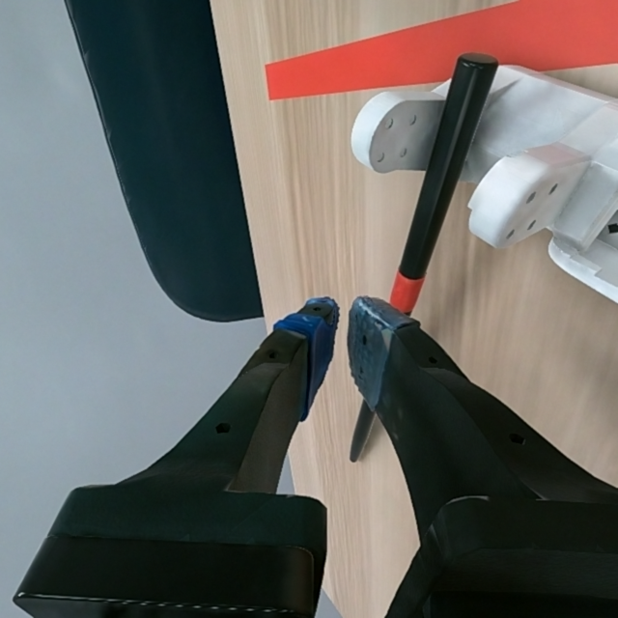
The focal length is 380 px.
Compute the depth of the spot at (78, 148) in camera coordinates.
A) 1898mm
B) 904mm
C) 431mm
B)
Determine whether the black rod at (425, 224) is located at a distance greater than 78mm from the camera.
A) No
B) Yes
B)
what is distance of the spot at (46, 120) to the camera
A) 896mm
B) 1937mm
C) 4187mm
A)
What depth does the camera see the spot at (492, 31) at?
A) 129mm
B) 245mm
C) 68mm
A)
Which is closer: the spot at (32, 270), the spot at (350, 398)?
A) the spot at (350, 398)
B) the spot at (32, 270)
A)
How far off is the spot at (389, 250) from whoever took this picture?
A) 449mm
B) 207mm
B)
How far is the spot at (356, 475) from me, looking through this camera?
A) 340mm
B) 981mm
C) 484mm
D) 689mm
A)
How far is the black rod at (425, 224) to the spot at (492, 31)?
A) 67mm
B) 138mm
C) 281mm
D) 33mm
A)
